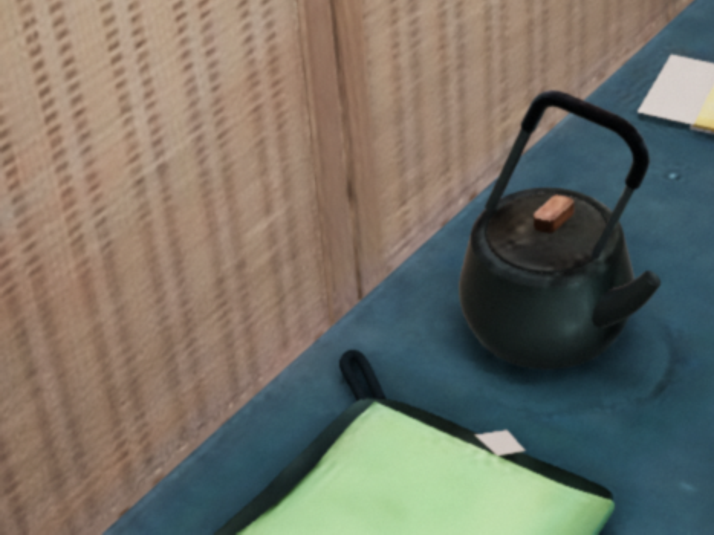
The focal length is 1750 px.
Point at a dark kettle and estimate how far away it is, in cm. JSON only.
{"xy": [541, 326], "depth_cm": 90.4}
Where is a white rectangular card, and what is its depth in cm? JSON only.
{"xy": [665, 98], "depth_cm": 110.7}
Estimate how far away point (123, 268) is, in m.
1.33
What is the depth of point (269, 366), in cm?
153.2
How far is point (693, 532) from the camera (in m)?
0.84
